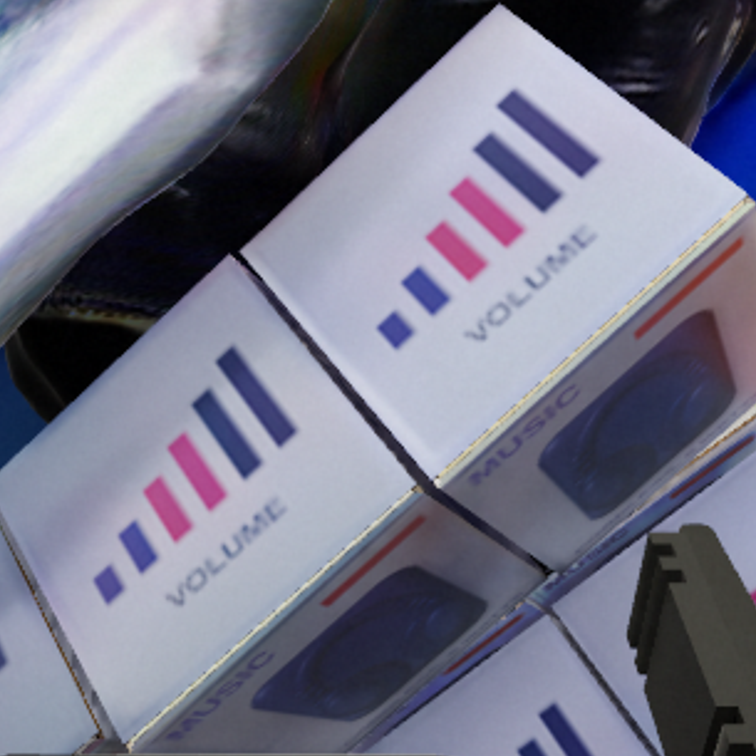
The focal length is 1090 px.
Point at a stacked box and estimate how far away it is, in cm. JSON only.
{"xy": [534, 276], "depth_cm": 25.7}
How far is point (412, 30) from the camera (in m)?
0.53
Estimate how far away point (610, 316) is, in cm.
24.5
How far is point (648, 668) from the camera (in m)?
0.12
